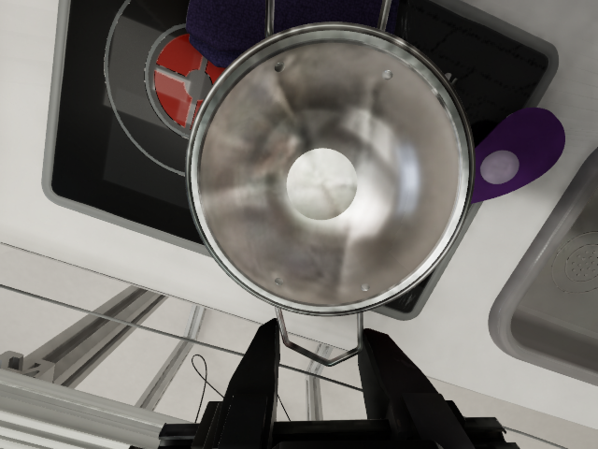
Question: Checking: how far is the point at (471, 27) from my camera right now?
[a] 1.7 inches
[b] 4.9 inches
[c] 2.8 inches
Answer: b

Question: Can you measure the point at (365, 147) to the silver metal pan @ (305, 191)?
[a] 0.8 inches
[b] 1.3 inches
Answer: b

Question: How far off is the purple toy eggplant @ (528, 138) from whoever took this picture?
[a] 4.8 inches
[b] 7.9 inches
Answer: a

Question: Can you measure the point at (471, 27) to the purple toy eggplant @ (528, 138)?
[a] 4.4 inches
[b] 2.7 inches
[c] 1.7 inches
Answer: b

